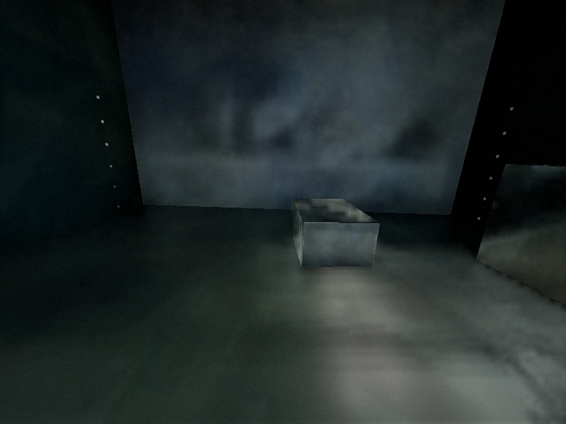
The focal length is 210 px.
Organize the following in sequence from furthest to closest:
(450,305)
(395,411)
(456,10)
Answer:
(456,10) > (450,305) > (395,411)

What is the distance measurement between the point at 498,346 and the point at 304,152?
323 mm

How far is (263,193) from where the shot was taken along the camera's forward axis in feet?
1.30

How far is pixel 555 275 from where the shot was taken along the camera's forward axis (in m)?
0.16

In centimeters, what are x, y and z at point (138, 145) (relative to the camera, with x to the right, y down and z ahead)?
(-25.6, -11.9, 37.7)

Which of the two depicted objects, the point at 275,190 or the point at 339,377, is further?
the point at 275,190

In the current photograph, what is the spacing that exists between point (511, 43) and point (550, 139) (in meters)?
0.16

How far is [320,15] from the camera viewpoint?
32.0cm

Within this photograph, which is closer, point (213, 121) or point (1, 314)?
point (1, 314)

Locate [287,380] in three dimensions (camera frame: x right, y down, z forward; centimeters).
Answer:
(0.2, 8.1, 10.2)

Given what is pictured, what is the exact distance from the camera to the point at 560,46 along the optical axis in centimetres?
24.5

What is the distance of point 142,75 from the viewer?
347 mm

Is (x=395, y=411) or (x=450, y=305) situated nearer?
(x=395, y=411)

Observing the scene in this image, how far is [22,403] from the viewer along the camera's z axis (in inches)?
3.53

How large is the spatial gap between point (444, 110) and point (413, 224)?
197mm

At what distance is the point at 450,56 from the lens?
331 mm

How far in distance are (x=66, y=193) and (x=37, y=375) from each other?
24.6 centimetres

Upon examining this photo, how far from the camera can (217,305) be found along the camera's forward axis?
0.15 m

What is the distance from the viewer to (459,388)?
0.331 ft

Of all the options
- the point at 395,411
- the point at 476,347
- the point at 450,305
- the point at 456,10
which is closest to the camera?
the point at 395,411

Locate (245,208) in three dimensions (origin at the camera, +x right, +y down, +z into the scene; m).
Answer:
(-0.071, -0.006, 0.398)

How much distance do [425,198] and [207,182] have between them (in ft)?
1.33

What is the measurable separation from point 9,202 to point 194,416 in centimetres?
28.1
